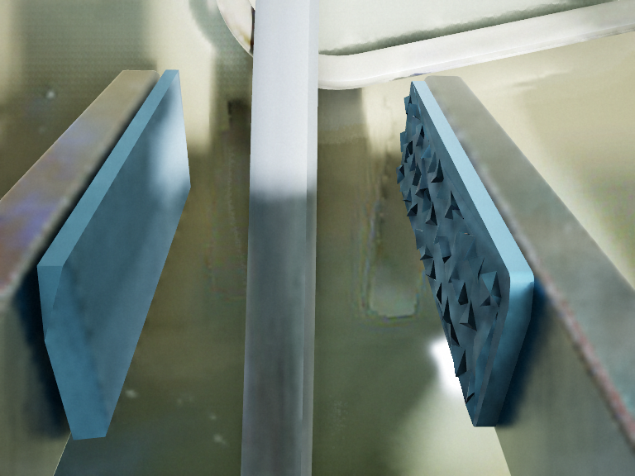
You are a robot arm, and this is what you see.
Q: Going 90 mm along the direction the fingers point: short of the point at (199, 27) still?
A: No.
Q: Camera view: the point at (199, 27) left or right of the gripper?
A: left
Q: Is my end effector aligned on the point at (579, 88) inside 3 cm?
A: No.
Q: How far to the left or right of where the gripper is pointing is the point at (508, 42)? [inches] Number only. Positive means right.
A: 1.4
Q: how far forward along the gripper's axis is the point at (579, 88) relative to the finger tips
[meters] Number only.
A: 0.041
